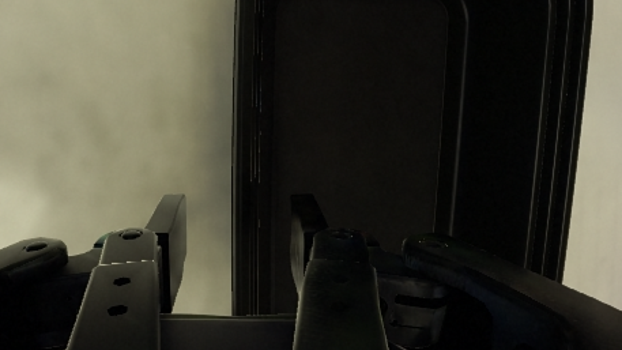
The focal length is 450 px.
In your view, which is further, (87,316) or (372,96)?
(372,96)

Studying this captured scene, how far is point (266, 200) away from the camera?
211mm

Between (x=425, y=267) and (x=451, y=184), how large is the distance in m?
0.163

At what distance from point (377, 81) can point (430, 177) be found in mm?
60

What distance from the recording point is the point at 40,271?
0.087 m

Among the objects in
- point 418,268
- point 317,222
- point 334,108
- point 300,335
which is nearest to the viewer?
point 300,335

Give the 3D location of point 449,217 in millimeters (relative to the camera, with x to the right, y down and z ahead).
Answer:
(72, 22, 258)

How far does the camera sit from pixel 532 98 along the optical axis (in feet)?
0.706

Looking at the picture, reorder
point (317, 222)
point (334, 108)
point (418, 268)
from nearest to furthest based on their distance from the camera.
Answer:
1. point (418, 268)
2. point (317, 222)
3. point (334, 108)

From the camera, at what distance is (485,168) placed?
0.239 meters

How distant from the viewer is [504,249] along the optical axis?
0.237 metres

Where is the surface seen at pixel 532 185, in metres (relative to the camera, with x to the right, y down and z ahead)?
(0.098, 0.004, 0.222)

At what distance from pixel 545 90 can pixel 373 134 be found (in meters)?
0.074

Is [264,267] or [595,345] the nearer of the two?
[595,345]

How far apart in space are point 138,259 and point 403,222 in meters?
0.176

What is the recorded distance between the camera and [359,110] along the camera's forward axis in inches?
8.63

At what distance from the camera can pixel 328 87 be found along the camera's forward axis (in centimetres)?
20.9

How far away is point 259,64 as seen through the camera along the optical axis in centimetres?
15.4

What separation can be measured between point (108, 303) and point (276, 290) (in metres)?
0.162

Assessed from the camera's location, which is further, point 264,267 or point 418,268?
point 264,267

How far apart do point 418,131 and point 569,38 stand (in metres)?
0.073

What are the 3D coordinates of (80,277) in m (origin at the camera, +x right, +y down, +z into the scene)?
(-0.049, 0.022, 0.092)

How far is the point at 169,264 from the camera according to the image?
0.365 feet
